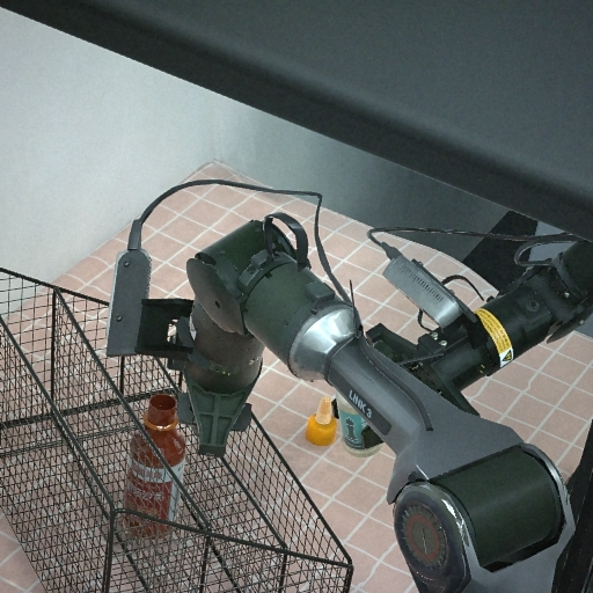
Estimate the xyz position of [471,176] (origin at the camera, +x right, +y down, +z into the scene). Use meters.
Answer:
(0.055, -0.038, 0.568)

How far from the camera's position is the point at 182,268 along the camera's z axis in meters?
2.05

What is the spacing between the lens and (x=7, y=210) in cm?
184.6

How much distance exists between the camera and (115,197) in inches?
81.03

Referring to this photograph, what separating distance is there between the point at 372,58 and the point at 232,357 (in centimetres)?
74.0

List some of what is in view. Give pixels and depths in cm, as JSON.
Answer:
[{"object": "black wire rack", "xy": [107, 569], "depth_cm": 137.2}]

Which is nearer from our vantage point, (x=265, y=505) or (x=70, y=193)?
(x=265, y=505)

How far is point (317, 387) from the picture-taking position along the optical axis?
1.90m

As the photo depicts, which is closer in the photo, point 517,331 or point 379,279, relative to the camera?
point 517,331

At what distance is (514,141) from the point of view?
0.56m

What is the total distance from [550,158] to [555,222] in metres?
0.03

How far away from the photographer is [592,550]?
137.4 cm

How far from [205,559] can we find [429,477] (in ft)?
1.33

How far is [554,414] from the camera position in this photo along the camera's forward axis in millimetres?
1918

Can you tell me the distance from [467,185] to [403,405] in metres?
0.53

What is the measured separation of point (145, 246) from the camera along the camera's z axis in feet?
6.82

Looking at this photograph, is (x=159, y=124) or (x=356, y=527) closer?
(x=356, y=527)

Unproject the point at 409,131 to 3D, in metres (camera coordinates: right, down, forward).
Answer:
(0.035, -0.051, 0.553)
